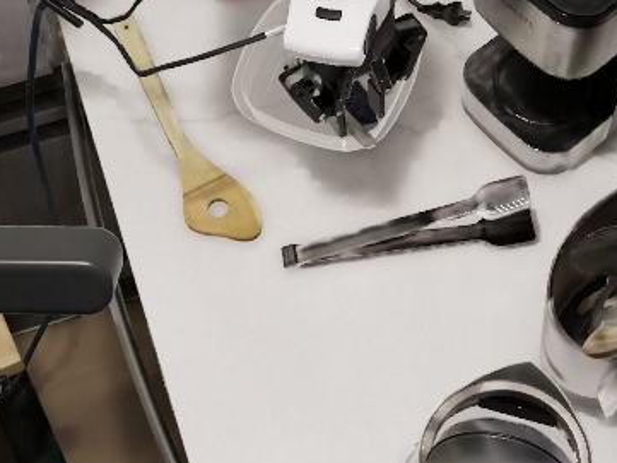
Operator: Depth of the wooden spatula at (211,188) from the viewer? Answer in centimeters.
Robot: Approximately 137 cm
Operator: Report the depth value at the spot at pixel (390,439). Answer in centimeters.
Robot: Approximately 125 cm
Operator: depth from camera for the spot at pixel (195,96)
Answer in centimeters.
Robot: Approximately 143 cm
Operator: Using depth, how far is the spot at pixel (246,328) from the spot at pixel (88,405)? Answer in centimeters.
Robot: Approximately 101 cm
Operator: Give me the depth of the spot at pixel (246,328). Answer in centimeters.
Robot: Approximately 130 cm
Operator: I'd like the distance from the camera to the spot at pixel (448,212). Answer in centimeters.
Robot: Approximately 129 cm
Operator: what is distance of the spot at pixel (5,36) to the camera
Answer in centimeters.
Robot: Approximately 228 cm
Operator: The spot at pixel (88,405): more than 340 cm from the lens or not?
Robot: No
